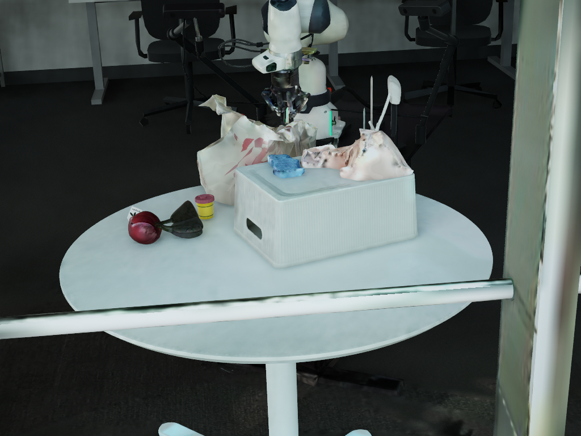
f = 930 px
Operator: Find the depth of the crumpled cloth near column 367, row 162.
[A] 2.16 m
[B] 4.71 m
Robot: A
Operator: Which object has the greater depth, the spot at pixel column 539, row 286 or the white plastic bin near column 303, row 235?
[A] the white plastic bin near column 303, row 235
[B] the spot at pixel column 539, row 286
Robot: A
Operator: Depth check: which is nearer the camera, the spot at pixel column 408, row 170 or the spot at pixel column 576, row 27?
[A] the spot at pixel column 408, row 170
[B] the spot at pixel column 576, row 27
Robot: B
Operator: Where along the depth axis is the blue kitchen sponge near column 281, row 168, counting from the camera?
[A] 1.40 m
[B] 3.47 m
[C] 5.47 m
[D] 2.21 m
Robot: D
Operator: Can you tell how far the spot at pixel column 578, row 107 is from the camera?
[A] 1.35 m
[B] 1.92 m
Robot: A
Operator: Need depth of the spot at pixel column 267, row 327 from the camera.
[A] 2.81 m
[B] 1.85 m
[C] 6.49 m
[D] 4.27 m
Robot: B
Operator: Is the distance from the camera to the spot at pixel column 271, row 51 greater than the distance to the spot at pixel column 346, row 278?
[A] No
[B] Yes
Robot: B
